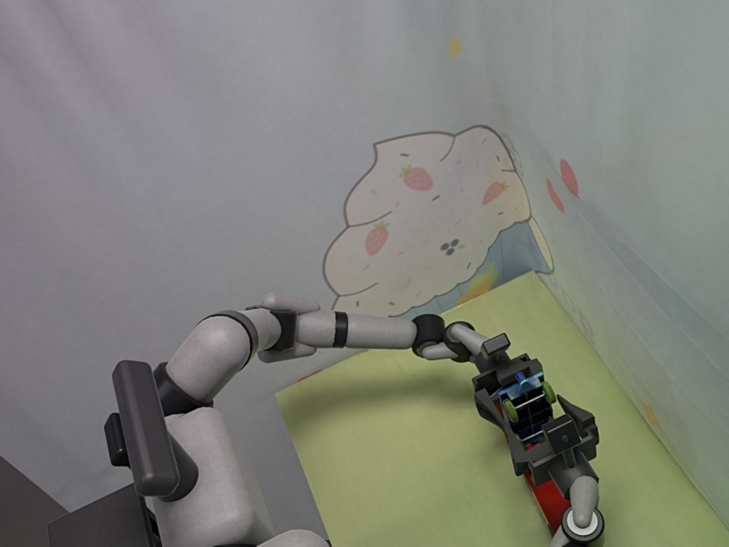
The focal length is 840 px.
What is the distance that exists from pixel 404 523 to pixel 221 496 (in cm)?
57.9

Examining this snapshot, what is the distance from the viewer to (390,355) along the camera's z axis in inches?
68.13

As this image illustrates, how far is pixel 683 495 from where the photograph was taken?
1.404 m

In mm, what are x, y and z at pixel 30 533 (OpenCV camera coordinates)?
(-1010, 786, 2555)

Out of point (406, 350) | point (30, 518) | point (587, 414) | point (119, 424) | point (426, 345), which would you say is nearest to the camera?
point (119, 424)

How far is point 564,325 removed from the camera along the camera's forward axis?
1.673 metres

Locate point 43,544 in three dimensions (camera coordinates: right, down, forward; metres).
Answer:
(-0.957, 0.808, 2.518)

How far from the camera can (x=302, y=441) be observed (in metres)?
1.651

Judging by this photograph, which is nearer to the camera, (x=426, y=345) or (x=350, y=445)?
(x=426, y=345)

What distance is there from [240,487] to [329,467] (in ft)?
1.977

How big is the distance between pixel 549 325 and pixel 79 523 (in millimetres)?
978

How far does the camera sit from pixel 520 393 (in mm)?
1255

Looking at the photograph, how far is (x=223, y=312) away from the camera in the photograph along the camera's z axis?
1185 millimetres

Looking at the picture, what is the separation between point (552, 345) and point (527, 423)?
0.347 m

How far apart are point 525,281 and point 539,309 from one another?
0.261ft

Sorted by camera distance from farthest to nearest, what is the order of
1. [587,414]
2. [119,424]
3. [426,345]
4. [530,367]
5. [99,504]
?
[426,345], [530,367], [587,414], [99,504], [119,424]

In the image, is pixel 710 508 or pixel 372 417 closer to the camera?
pixel 710 508

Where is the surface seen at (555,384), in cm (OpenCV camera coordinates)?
(36.1, 20.9, 159.5)

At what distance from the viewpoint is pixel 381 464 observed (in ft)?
5.179

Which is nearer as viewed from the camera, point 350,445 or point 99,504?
point 99,504

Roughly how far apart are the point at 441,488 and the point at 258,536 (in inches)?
22.80

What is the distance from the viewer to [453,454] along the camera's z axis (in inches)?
61.24

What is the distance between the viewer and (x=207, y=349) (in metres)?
1.111
